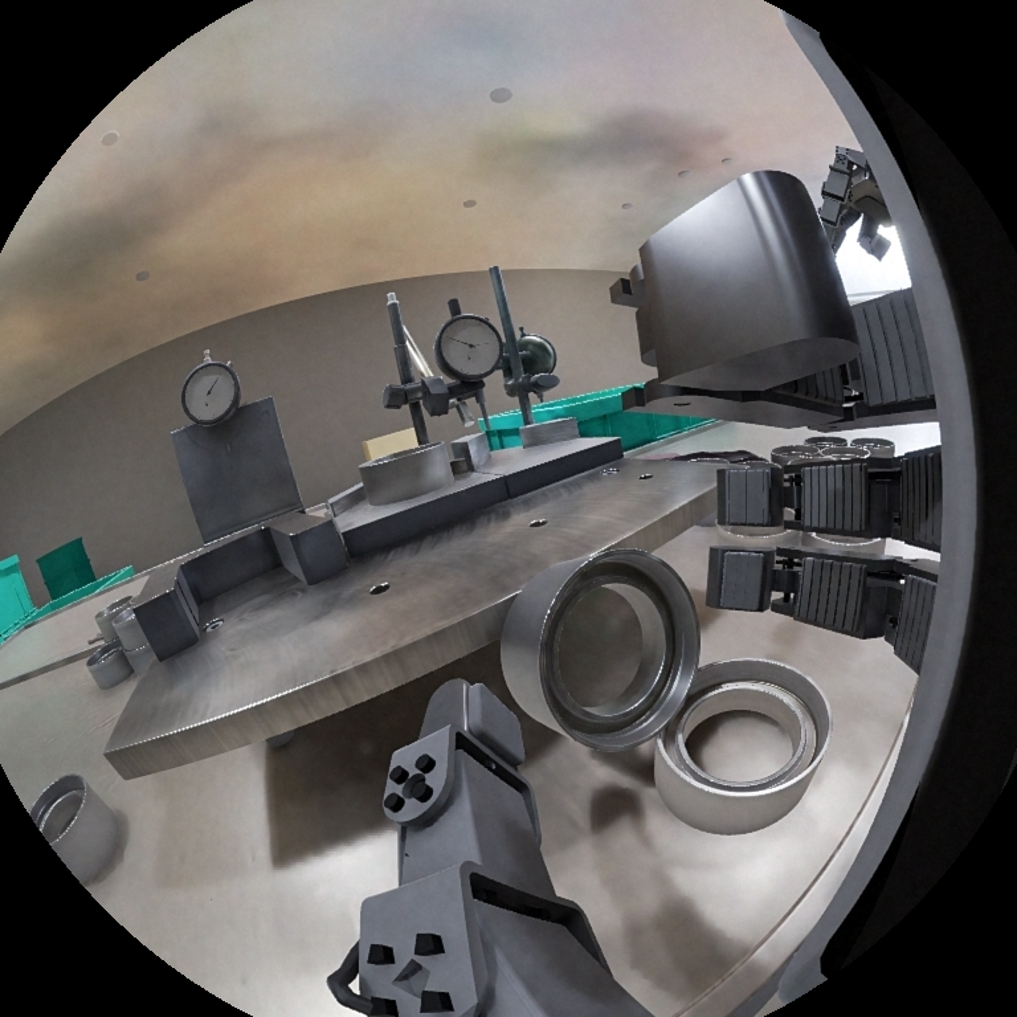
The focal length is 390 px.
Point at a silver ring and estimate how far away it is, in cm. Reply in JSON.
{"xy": [383, 478], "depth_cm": 26.5}
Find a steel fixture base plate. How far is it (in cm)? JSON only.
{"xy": [401, 624], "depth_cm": 13.8}
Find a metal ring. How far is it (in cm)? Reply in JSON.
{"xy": [664, 669], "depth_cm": 13.3}
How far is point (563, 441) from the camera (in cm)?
37.2
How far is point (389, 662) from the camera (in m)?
0.122
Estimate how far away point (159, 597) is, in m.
0.134
